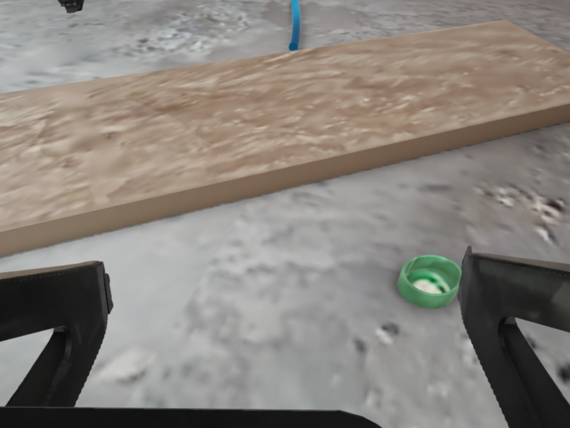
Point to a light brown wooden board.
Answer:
(452, 78)

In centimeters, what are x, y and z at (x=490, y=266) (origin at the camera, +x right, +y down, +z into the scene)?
(4.1, 1.0, 8.4)

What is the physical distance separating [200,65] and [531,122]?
28.4 centimetres

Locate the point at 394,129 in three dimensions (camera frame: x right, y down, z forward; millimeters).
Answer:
(81, -63, 316)

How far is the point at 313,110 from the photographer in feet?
1.092

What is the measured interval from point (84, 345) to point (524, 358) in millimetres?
87

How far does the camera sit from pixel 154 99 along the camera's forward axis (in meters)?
0.340

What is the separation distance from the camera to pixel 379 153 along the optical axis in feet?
1.003

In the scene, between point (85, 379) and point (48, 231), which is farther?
point (48, 231)

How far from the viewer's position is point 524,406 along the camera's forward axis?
0.243ft

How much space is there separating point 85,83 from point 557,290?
1.234 ft

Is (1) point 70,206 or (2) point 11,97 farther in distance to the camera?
(2) point 11,97

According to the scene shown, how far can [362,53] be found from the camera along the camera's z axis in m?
0.407

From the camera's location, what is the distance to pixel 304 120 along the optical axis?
1.057 ft

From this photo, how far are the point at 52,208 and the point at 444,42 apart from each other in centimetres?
38.4

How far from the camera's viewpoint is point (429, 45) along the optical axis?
0.423 meters

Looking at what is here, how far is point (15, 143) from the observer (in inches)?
11.64

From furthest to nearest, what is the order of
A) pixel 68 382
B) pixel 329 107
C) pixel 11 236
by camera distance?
1. pixel 329 107
2. pixel 11 236
3. pixel 68 382

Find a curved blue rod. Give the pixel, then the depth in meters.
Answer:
[296, 31], 0.467 meters

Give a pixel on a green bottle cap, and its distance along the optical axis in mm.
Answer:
(423, 278), 241 mm
